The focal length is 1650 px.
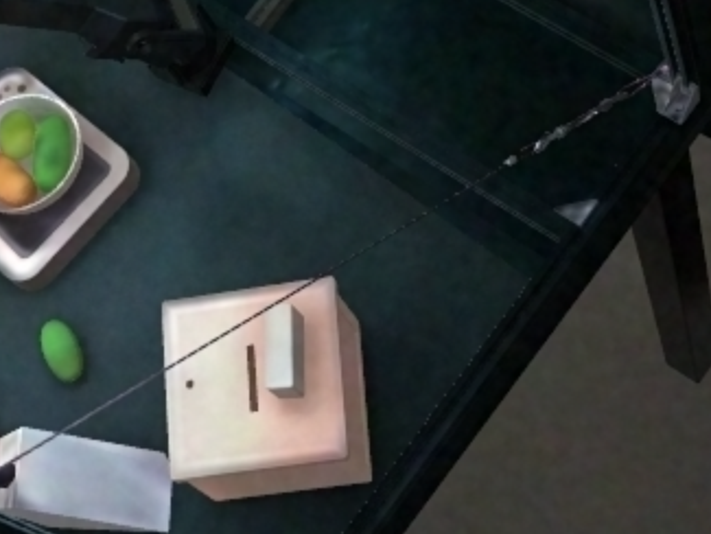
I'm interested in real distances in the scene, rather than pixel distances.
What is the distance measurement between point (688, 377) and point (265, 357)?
966 millimetres

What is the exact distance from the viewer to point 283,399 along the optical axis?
52.58 inches

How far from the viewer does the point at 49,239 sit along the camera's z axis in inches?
60.11

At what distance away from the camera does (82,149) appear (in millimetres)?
1530

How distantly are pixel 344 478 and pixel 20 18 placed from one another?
0.476 metres

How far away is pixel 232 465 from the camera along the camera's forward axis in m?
1.327

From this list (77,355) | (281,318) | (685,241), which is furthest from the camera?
(685,241)

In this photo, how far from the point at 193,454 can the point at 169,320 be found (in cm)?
11.9

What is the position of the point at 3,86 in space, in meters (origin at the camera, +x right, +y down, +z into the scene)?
(-0.344, -0.176, 1.597)

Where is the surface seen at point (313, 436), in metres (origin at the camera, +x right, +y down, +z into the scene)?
(-0.033, 0.135, 1.319)

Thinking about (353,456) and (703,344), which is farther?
(703,344)

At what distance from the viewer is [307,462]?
4.308 feet

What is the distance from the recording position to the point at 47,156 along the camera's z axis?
1.516 m

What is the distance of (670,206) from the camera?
1.587 meters

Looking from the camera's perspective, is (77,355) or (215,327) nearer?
(215,327)

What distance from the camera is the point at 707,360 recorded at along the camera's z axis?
6.894ft

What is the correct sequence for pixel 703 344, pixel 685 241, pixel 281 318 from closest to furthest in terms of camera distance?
pixel 281 318 → pixel 685 241 → pixel 703 344

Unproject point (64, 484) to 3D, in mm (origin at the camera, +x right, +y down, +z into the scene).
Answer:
(-244, 183, 1375)

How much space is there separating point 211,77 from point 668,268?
52.7 centimetres

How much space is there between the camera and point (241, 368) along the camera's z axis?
1353 millimetres

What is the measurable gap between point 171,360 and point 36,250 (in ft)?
0.762

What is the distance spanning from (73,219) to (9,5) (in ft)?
0.777

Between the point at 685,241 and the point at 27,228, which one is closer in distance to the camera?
the point at 27,228
